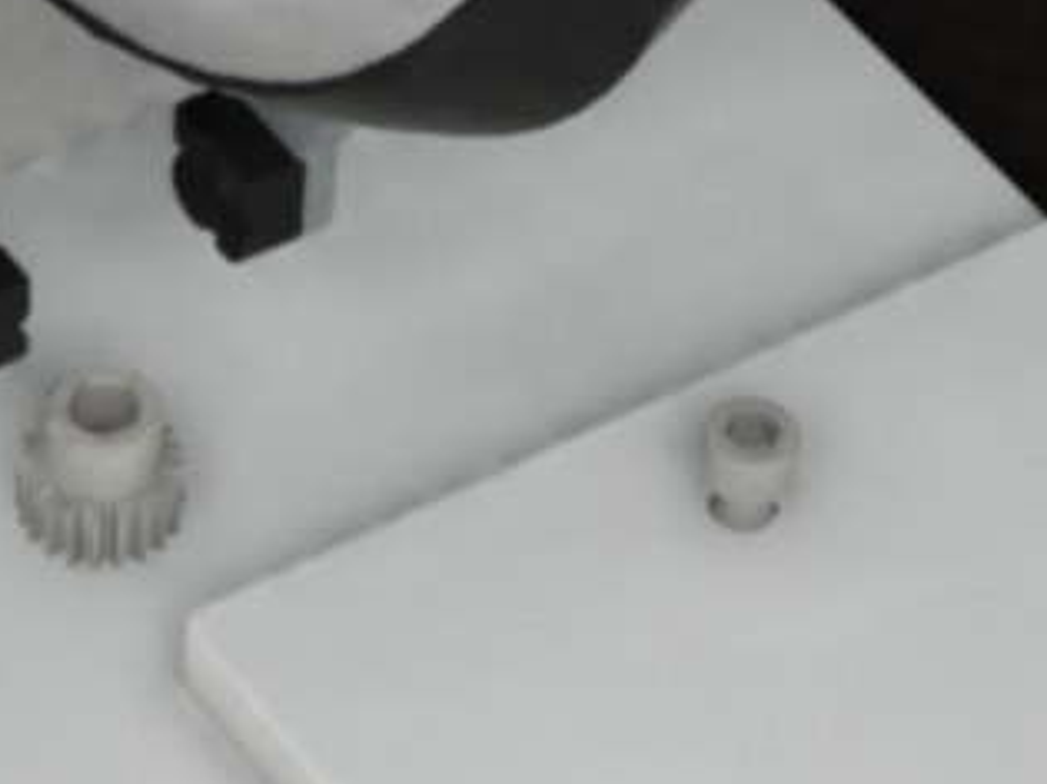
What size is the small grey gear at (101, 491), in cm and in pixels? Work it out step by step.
Physical size ≈ 2.7 cm
Edge pixels: (101, 366), (101, 564)
Size in pixels = 564 - 366 = 198 px
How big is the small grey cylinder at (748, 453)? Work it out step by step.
Physical size ≈ 1.9 cm
Edge pixels: (740, 530), (755, 395)
Size in pixels = √((755 - 740)² + (530 - 395)²) = 136 px
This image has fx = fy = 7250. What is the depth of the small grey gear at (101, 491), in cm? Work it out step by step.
Distance = focal length × physical size / size in pixels = 7250 × 2.7 / 198 = 98.9 cm
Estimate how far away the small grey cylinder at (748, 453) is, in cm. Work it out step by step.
Distance = focal length × physical size / size in pixels = 7250 × 1.9 / 136 = 101.3 cm
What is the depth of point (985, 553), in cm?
96.6
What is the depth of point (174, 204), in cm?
103.4
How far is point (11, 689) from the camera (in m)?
0.969
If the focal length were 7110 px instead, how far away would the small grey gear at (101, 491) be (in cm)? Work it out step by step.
Distance = focal length × physical size / size in pixels = 7110 × 2.7 / 198 = 97.0 cm
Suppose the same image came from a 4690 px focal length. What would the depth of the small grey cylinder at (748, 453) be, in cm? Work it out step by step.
Distance = focal length × physical size / size in pixels = 4690 × 1.9 / 136 = 65.5 cm
